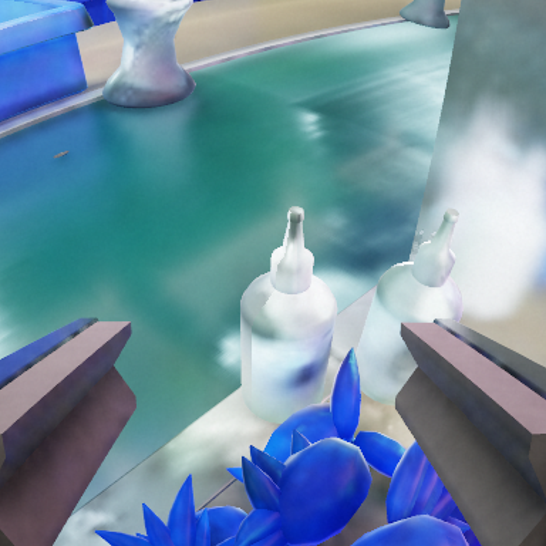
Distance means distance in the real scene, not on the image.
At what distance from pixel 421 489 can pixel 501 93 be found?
15.5 centimetres

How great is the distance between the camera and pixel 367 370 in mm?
235

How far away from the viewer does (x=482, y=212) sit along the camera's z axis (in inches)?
9.10

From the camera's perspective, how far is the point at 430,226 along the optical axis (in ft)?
0.84

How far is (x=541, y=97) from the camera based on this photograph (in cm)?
18.8

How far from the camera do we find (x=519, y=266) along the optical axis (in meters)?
0.23

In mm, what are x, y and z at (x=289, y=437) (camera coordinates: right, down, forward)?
(6, 61, 195)

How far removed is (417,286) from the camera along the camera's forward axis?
205mm

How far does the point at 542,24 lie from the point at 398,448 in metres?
0.17

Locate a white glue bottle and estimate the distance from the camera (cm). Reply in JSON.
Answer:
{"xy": [272, 333], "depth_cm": 19.4}

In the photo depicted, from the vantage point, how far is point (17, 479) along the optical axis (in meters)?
0.06

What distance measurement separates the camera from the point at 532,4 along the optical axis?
173 millimetres

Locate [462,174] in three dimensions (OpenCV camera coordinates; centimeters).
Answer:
(8.3, -4.6, 23.0)
